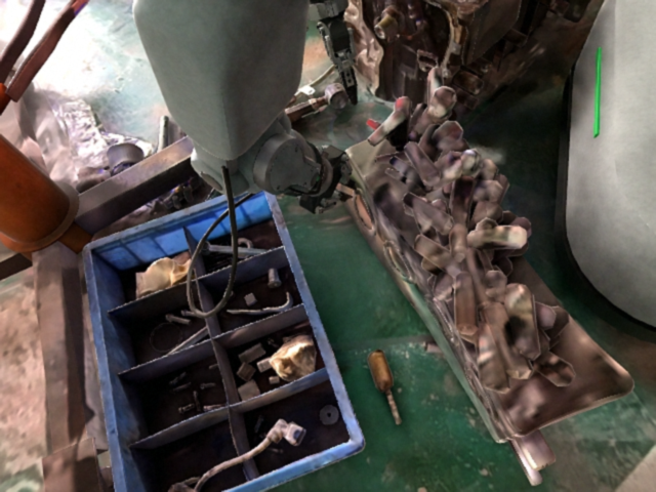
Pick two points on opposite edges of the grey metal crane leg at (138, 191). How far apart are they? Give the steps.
Physical size ≈ 6.8 cm
Opposite edges: (126, 169), (145, 203)
Apparent size = √((145 - 126)² + (203 - 169)²) = 39 px
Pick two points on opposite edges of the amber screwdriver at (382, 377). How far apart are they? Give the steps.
Physical size ≈ 10.9 cm
Opposite edges: (373, 350), (398, 424)
Apparent size = √((398 - 373)² + (424 - 350)²) = 78 px
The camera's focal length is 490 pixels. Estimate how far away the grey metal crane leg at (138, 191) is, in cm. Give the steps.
Depth = focal length × physical size / apparent size = 490 × 6.8 / 39 = 85.4 cm
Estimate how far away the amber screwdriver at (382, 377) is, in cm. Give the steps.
Depth = focal length × physical size / apparent size = 490 × 10.9 / 78 = 68.5 cm
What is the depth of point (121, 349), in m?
0.76
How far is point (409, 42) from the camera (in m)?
0.81
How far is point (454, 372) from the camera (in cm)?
73.5
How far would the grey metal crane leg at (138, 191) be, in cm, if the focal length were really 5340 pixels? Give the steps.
Depth = focal length × physical size / apparent size = 5340 × 6.8 / 39 = 931.1 cm
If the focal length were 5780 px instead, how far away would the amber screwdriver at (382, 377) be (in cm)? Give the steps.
Depth = focal length × physical size / apparent size = 5780 × 10.9 / 78 = 807.7 cm
